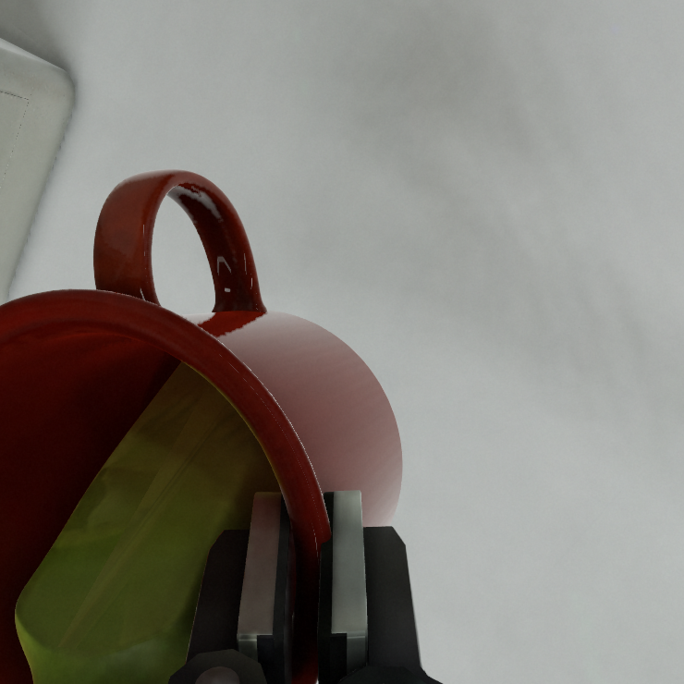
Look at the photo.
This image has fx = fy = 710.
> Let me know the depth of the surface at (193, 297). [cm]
35.0
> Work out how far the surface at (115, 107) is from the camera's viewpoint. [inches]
14.0
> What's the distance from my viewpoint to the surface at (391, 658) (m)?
0.093
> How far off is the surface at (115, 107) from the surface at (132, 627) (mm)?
297
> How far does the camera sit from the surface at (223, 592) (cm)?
10.5
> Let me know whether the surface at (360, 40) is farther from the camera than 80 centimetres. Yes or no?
no
